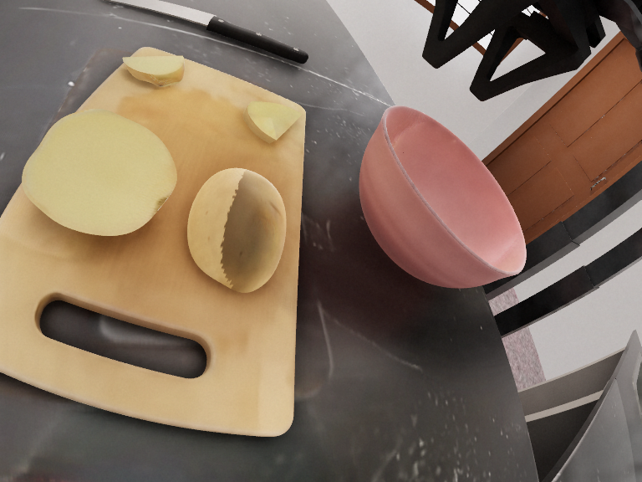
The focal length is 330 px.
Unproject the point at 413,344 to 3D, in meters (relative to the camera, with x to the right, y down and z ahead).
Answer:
(0.063, 0.070, 0.208)

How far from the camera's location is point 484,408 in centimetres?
21.0

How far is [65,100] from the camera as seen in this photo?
0.16 m

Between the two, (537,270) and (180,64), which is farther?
(537,270)

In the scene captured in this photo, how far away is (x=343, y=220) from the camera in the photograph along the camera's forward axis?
0.780ft

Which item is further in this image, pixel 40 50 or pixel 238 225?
pixel 40 50

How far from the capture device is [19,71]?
14.6 centimetres

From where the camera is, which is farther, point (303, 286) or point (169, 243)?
point (303, 286)

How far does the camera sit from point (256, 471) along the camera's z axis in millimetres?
119

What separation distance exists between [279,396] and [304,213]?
123 mm

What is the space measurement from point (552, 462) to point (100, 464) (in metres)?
0.99

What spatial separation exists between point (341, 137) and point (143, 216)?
0.727ft

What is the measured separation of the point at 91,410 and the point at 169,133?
6.31 inches

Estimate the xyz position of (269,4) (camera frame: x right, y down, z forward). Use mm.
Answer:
(-87, -398, 446)

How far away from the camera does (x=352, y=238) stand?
233 mm

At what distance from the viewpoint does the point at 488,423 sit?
8.05 inches

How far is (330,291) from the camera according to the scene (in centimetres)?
19.7
